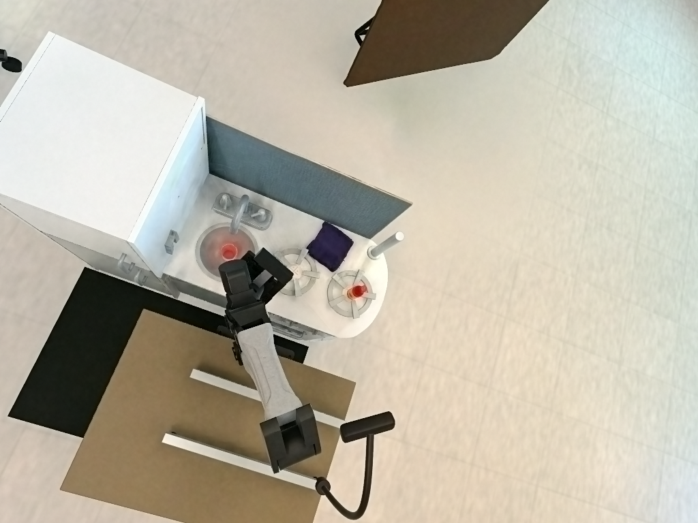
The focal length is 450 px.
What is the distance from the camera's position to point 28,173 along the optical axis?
2.497 ft

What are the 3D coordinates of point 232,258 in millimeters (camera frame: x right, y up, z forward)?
(-310, 8, 1199)

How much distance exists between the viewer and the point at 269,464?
3.276 feet

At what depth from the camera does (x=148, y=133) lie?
0.83m

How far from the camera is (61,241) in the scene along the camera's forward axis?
43.25 inches

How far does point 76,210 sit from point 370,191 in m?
0.58

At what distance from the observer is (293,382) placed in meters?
1.08

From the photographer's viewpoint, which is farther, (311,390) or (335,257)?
(335,257)

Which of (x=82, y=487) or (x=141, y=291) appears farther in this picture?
(x=141, y=291)

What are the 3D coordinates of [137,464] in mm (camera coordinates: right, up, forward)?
(-453, -434, 962)

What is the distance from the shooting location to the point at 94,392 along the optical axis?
147.9 centimetres

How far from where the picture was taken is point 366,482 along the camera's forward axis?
701 millimetres

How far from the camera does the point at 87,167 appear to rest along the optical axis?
2.587 ft

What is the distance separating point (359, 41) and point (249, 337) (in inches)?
63.80

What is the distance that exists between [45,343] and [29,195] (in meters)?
0.93

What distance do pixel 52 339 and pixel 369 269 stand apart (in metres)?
1.07

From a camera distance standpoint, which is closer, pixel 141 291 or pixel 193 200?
pixel 193 200
